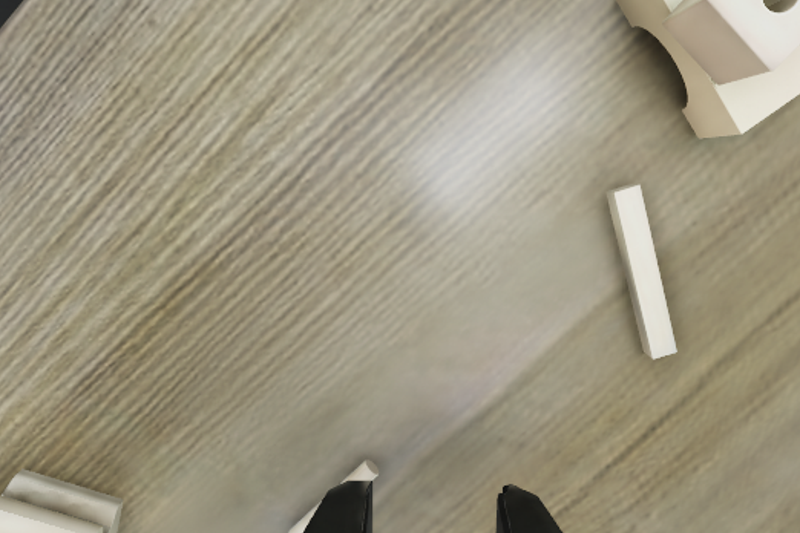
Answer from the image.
<question>Along the approach direction, how far is the light wooden block seen at (59, 515) past the fingertips? Answer in a sentence.</question>
<answer>Ignoring sideways offset, the light wooden block seen at (59, 515) is ahead of the fingertips along the approach axis by 61mm.</answer>
<question>Determine if the light wooden block seen at (59, 515) is positioned left of the end effector.</question>
<answer>yes</answer>
<question>alignment move for pixel (569, 71)? Answer in a sentence.</question>
<answer>The alignment correction needed for pixel (569, 71) in the end effector's frame is 52mm to the right and 122mm up.</answer>
